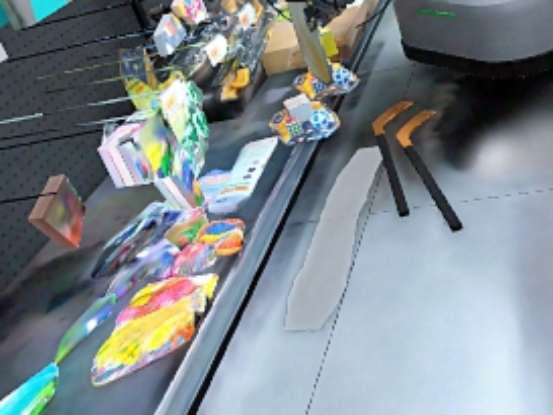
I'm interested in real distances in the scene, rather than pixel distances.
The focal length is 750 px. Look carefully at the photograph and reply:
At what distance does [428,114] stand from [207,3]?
0.643m

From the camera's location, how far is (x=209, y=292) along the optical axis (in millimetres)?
1247

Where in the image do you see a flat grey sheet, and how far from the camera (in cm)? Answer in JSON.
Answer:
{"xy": [329, 270], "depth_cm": 145.6}

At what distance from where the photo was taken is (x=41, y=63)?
65.47 inches

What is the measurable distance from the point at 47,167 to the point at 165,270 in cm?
46.7

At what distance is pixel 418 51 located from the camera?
206.5cm

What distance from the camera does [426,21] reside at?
6.435 ft

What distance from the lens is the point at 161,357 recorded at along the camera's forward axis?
3.767ft

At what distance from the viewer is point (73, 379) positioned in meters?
1.185

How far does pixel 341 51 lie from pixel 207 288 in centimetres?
95.8

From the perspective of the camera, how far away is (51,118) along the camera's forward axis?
167.4 cm

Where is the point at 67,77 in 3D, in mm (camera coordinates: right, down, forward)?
(-465, -297, 1736)

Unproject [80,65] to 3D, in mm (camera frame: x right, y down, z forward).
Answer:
(-450, -333, 1780)

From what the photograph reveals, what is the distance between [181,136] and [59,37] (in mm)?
402

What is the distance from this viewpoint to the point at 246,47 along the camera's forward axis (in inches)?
77.88
